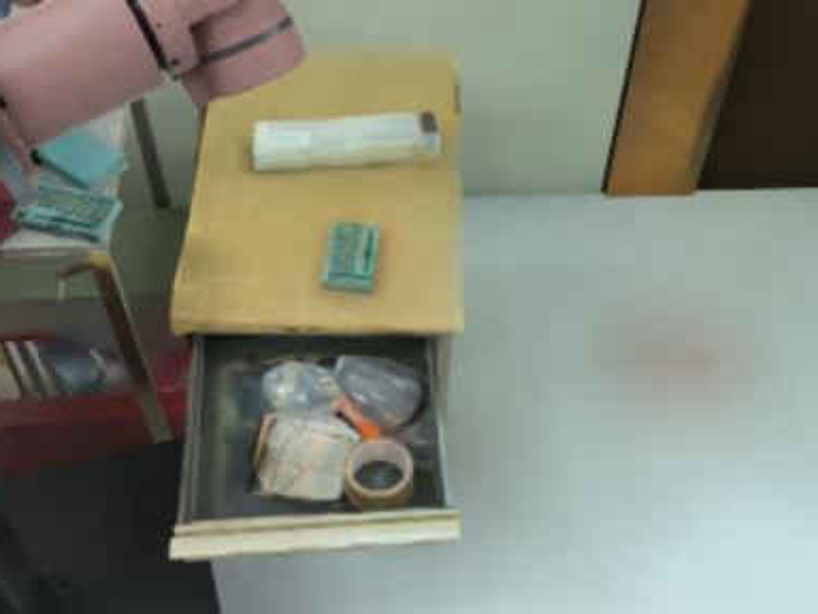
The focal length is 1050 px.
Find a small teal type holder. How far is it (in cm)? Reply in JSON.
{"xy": [346, 248], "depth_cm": 152.3}
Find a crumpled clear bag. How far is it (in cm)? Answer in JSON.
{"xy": [299, 391], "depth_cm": 149.9}
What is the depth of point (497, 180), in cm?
244.3
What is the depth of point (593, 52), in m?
2.182
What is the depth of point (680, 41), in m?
2.167
